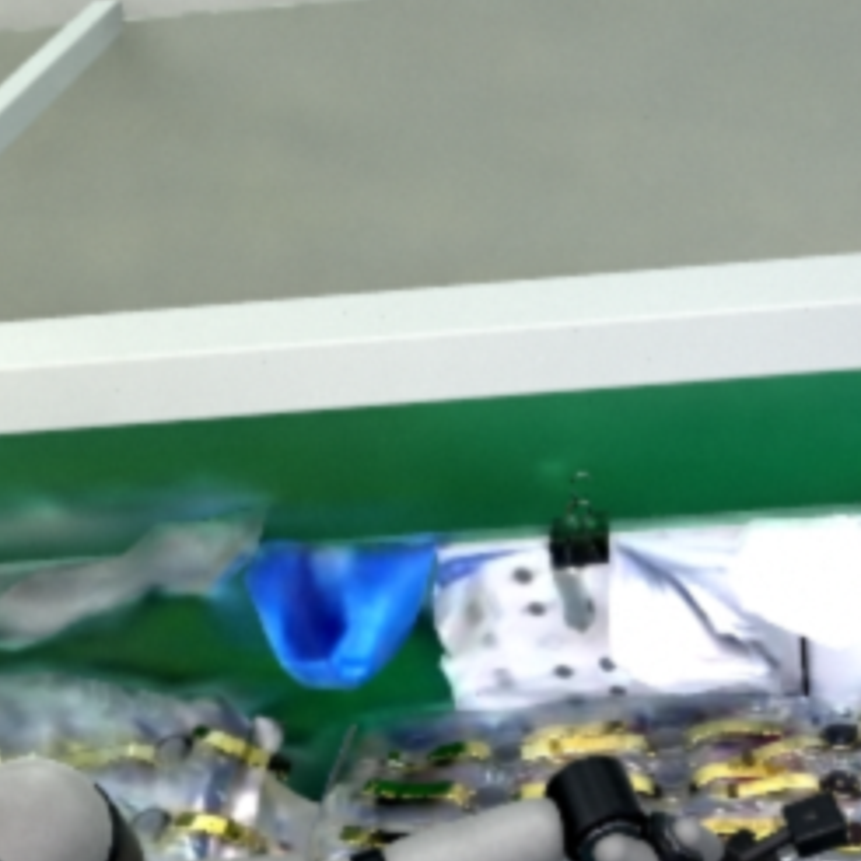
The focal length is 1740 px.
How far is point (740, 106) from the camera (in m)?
1.48
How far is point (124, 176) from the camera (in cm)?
152.4
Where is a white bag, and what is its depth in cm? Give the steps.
Position in the image: (652, 589)
Endpoints: (694, 692), (700, 539)
Size in pixels = √((700 - 694)² + (692 - 539)²) = 153 px
True size ≈ 14.1 cm
Depth = focal length · true size / size in pixels = 1740 · 14.1 / 153 = 160.4 cm
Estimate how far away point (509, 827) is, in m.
1.21
